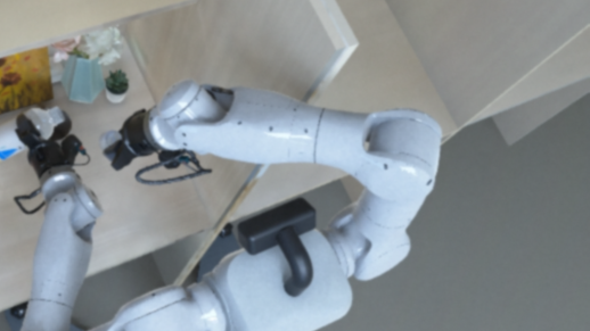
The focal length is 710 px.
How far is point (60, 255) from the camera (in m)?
1.321
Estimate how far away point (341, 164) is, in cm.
102.2
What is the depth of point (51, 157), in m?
1.442
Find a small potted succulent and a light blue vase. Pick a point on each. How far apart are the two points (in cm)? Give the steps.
Small potted succulent: at (120, 88), depth ≈ 176.7 cm
Light blue vase: at (82, 72), depth ≈ 166.5 cm
Gap in the image plane ≈ 7.6 cm
Depth gap = 176.7 - 166.5 = 10.2 cm
Total distance = √(gap in the image plane² + depth gap²) = √(7.6² + 10.2²) = 12.7 cm
